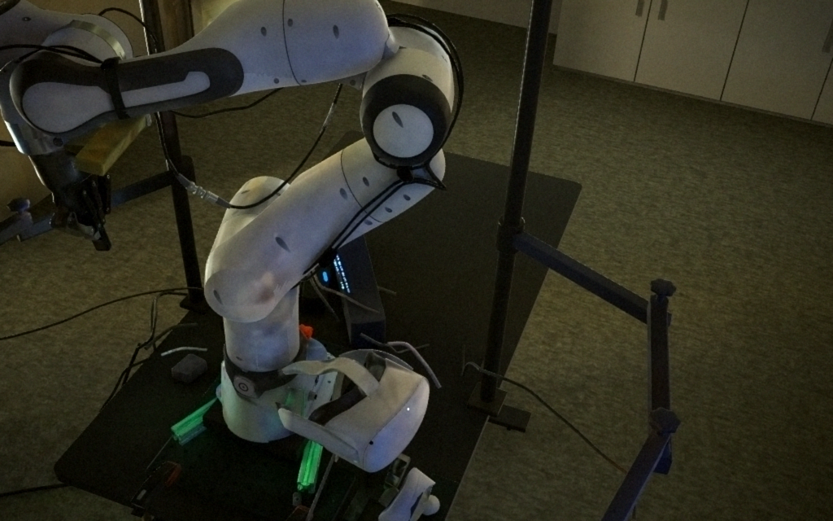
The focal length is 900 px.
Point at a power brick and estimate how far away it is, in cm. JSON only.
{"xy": [192, 362], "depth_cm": 157.7}
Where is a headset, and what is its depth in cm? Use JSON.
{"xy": [389, 413], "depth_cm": 122.0}
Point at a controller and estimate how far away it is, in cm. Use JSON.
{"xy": [411, 499], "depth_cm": 124.2}
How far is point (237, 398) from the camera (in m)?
1.381
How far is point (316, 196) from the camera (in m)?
1.147
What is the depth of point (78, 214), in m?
1.220
